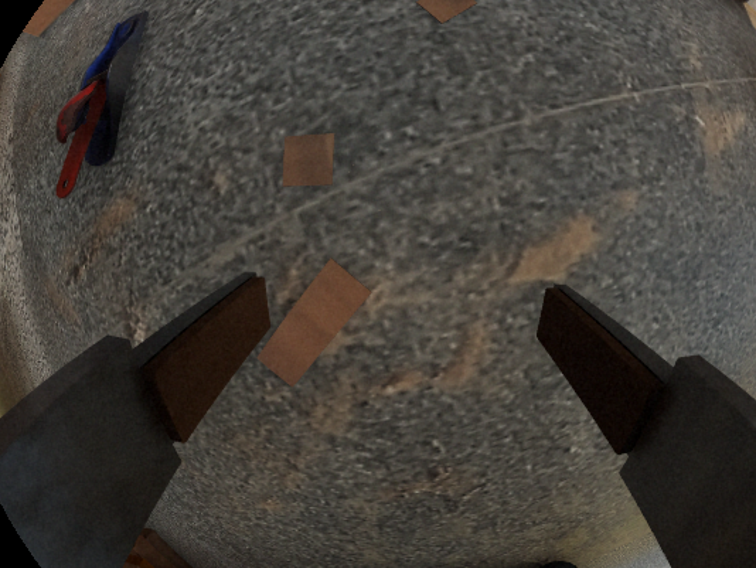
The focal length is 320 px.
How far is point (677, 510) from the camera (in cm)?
2.8
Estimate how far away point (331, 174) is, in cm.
16.9
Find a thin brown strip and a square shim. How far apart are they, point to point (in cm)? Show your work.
Thin brown strip: pixel (317, 317), depth ≈ 18.5 cm
Square shim: pixel (436, 6), depth ≈ 14.8 cm
Offset in the image plane ≈ 20.6 cm
Depth offset = 18.5 - 14.8 = 3.7 cm
Distance = sqrt(offset in the image plane^2 + depth offset^2) = sqrt(20.6^2 + 3.7^2) = 20.9 cm
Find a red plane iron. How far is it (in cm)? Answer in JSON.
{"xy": [98, 105], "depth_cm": 13.2}
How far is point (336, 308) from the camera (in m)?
0.185
